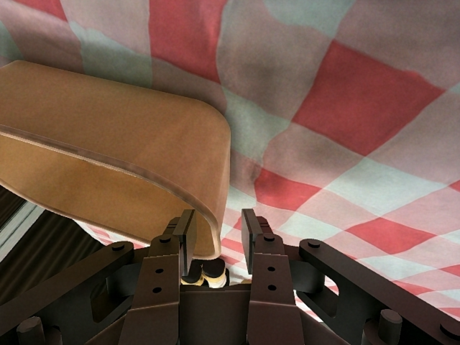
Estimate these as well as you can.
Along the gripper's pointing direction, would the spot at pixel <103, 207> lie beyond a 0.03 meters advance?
Yes

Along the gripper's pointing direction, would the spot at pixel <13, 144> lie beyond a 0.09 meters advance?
No

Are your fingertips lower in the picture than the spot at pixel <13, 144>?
Yes

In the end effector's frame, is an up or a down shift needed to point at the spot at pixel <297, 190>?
up

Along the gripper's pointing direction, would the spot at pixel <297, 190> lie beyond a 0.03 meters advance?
No

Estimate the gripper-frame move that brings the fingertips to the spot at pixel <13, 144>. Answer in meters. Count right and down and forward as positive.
(-0.142, -0.048, 0.035)

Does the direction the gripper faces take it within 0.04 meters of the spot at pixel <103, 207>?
No

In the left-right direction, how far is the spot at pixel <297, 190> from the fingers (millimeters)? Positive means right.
51

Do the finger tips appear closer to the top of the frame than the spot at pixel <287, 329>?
Yes

